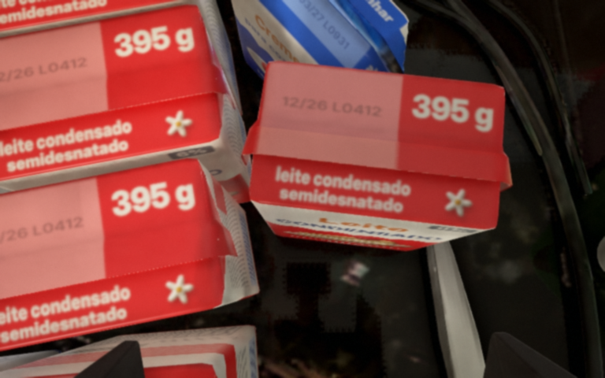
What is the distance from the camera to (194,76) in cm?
14.4

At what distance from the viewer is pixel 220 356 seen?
148mm

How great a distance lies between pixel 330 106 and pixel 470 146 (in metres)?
0.039

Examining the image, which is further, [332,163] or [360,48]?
[360,48]

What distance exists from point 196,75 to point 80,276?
6.0 centimetres

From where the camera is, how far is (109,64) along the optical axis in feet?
0.481

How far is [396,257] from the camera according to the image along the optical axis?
25.0 centimetres

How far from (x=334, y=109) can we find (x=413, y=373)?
149 millimetres

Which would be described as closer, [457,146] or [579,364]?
[457,146]

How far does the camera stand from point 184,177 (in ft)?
0.467

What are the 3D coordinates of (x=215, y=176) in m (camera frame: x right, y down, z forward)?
(-0.030, -0.004, 0.185)

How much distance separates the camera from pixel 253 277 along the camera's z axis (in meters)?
0.228

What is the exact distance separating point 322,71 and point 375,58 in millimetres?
39

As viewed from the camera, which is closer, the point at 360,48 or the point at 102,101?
the point at 102,101

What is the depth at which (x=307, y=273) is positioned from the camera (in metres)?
0.249

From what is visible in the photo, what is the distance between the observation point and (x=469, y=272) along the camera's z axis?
0.249 m

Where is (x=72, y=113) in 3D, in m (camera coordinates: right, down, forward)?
(-0.061, -0.020, 0.142)
